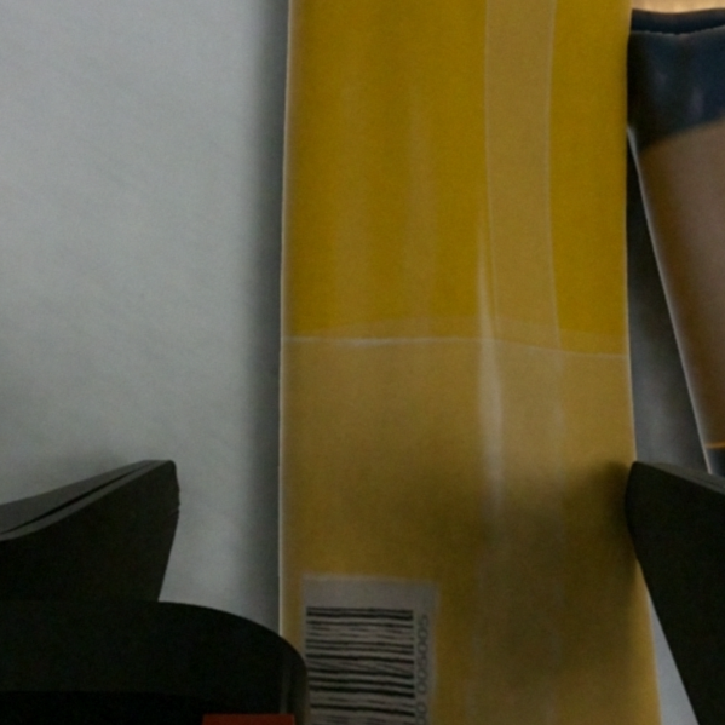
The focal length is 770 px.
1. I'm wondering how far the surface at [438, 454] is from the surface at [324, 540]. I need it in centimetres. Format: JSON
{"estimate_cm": 2.7}
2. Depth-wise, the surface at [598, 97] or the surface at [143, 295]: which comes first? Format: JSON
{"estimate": "surface at [598, 97]"}
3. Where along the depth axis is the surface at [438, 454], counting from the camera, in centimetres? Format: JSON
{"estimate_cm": 14.0}
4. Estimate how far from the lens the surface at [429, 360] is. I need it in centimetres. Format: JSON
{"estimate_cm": 14.2}
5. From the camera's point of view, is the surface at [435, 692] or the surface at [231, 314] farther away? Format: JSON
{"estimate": "surface at [231, 314]"}
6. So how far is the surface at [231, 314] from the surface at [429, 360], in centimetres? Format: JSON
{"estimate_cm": 5.8}
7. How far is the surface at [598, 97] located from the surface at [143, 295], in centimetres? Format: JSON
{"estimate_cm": 10.8}
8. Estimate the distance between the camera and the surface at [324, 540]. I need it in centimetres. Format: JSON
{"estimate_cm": 14.4}
